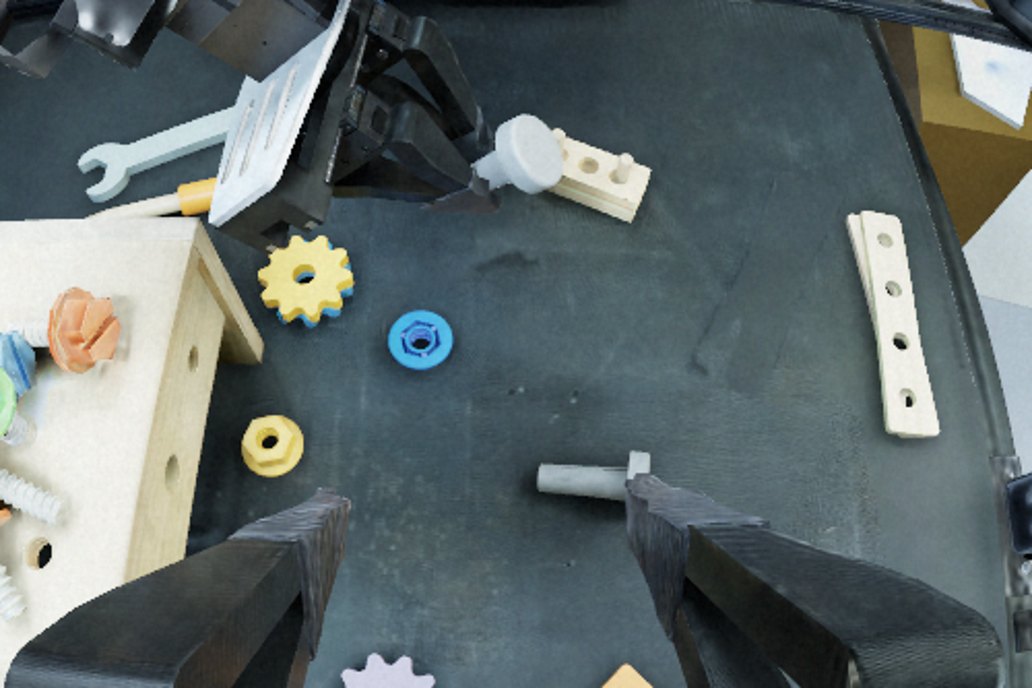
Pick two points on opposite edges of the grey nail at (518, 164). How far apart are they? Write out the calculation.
Actual span ≈ 3.5 cm
Endpoints: (493, 190), (551, 132)
Apparent span = sqrt((551 - 493)^2 + (190 - 132)^2) = 82 px
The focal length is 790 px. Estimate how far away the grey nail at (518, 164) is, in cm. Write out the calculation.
Distance = focal length * actual span / apparent span = 790 * 3.5 / 82 = 33.7 cm
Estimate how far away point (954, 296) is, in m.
0.440
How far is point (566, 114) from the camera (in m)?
0.499
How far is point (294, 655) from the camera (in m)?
0.119
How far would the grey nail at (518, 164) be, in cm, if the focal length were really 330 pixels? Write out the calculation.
Distance = focal length * actual span / apparent span = 330 * 3.5 / 82 = 14.1 cm
